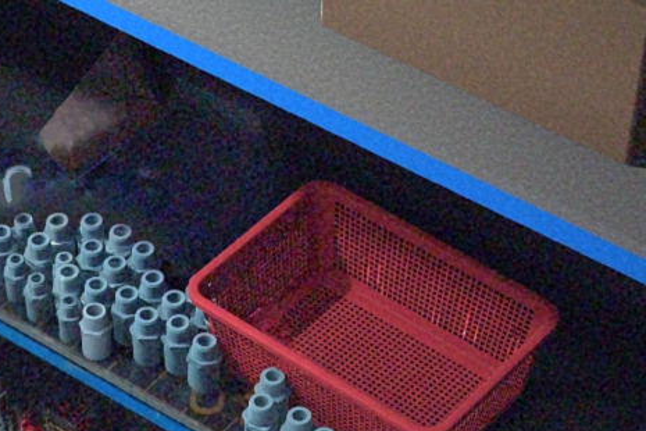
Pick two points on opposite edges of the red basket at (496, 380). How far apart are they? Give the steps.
Physical span: about 33.5 cm
Opposite edges: (234, 241), (506, 409)
Apparent span = sqrt((506 - 234)^2 + (409 - 241)^2) = 320 px
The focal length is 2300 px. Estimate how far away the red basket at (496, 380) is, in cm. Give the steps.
Distance = focal length * physical span / apparent span = 2300 * 33.5 / 320 = 240.8 cm
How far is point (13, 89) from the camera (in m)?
2.786
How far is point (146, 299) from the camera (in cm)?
247.2
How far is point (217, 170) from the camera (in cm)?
268.1
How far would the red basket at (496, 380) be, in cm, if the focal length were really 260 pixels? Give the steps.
Distance = focal length * physical span / apparent span = 260 * 33.5 / 320 = 27.2 cm
